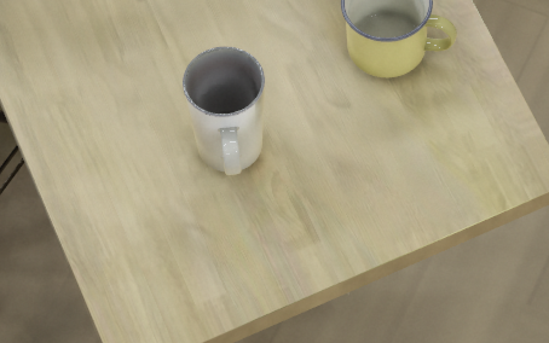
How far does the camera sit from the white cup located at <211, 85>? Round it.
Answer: 2.9 metres
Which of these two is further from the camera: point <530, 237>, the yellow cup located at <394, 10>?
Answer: Point <530, 237>
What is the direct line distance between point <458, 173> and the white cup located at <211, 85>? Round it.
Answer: 0.3 metres
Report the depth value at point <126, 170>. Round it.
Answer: 2.9 metres
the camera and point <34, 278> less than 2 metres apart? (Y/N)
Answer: N
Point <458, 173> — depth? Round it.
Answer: 2.9 metres
